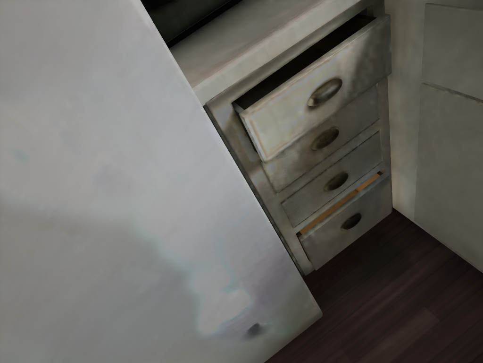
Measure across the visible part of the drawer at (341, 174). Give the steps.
Actual span ≈ 33.8 cm
Edge pixels: (286, 215), (380, 146)
Span in the image = √((380 - 286)² + (215 - 146)²) = 117 px
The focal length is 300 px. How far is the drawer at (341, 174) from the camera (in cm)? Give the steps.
Distance from the camera = focal length · actual span / span in the image = 300 · 33.8 / 117 = 86.7 cm
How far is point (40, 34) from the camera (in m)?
0.261
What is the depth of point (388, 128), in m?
0.842
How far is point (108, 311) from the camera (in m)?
0.486
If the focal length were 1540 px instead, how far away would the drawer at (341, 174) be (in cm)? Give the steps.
Distance from the camera = focal length · actual span / span in the image = 1540 · 33.8 / 117 = 444.9 cm
